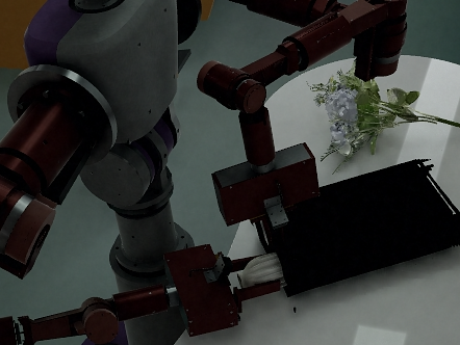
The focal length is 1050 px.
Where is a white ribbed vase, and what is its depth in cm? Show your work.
Location: (250, 276)
Endpoints: (238, 281), (281, 268)
Size in the image = √((281 − 238)² + (281 − 268)²) = 45 px
True size ≈ 7.5 cm
Distance = focal length × true size ÷ size in the image = 1050 × 7.5 ÷ 45 = 175.0 cm
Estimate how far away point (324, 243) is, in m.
1.764
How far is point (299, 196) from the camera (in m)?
1.710
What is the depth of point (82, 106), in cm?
151.4
